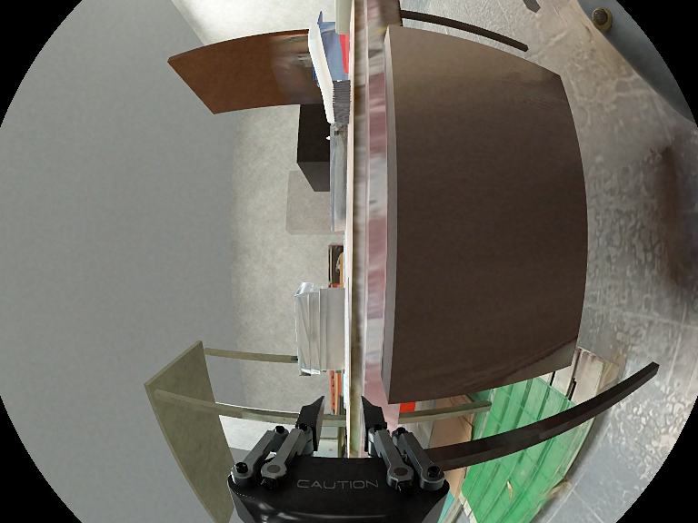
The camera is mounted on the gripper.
**Between the point at 323,85 and the point at 553,391, which is nearer the lens?**
the point at 323,85

**Say the depth of the point at 453,434.**
1.160 metres

**Can you measure the point at 528,481 to the point at 453,434?**
0.705 metres

